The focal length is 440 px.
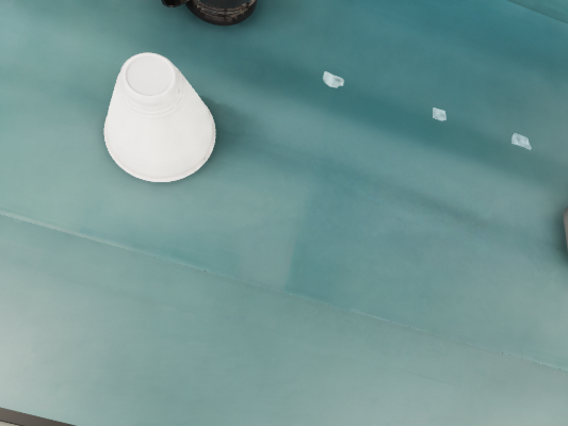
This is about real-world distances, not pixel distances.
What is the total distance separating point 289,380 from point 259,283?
71mm

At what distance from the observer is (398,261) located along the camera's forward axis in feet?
1.148

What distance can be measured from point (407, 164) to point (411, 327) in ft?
0.441

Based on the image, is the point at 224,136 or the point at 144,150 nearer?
the point at 144,150

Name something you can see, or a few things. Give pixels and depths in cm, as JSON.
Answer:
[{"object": "white cup", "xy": [150, 91], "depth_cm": 26.6}]

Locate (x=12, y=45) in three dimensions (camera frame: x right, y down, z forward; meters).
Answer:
(-0.205, -0.127, 0.342)

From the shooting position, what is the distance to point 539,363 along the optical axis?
1.145 feet

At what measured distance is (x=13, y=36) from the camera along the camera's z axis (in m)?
0.344

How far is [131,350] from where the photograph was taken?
303mm

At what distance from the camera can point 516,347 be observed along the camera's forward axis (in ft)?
1.143

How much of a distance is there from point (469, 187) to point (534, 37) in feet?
0.612

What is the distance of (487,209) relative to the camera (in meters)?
0.376

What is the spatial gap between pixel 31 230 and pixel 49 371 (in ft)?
0.311

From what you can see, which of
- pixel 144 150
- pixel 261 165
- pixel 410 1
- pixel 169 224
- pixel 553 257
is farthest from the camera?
pixel 410 1

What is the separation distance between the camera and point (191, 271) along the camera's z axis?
12.68 inches

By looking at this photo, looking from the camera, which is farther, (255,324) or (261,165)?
(261,165)

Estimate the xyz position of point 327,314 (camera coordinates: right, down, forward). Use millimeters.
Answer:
(33, 76, 331)

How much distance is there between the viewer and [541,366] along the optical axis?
1.144ft
